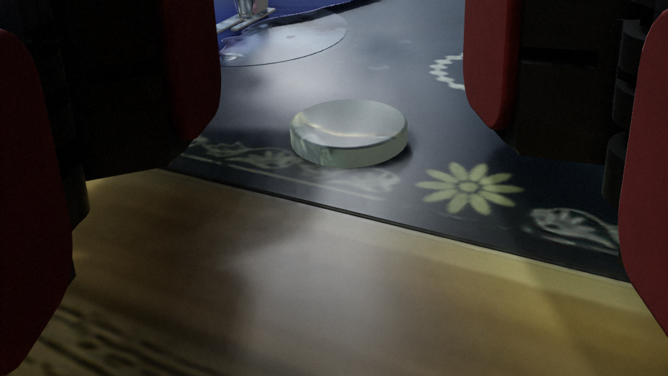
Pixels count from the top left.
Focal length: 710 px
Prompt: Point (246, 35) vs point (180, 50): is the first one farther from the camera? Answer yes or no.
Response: yes

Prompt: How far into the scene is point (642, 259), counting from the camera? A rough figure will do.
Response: 8 cm

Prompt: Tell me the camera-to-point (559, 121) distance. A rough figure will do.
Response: 13 cm

